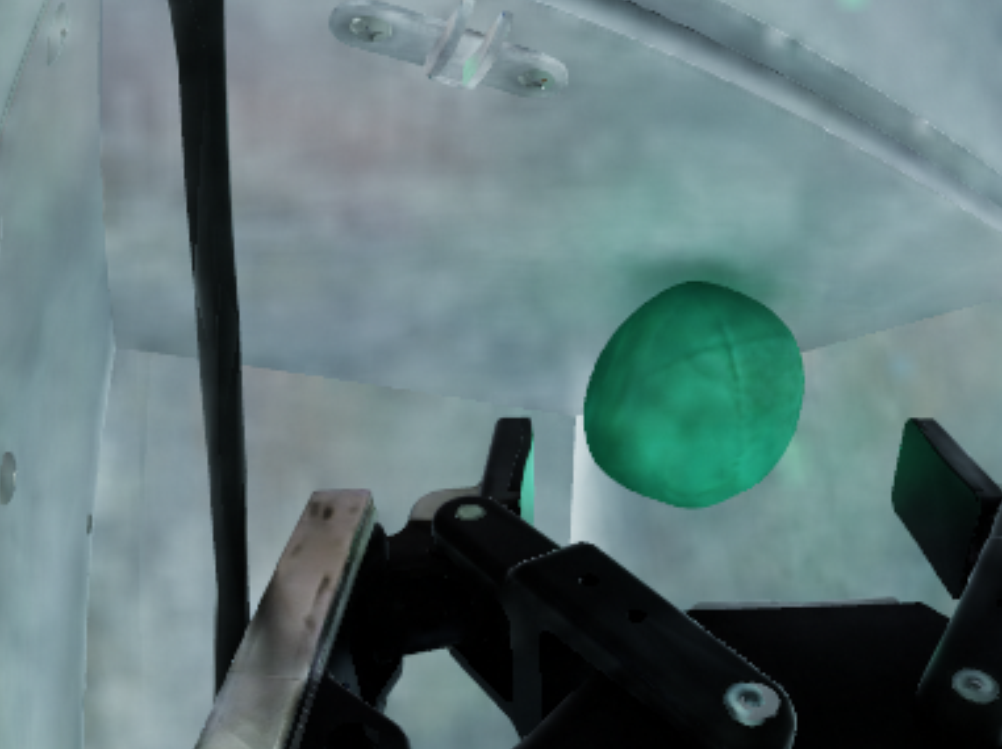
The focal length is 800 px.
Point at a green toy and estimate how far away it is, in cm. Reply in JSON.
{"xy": [664, 403], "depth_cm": 20.1}
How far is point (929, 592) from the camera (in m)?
0.22
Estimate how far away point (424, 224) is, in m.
0.20
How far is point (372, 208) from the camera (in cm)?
18.8
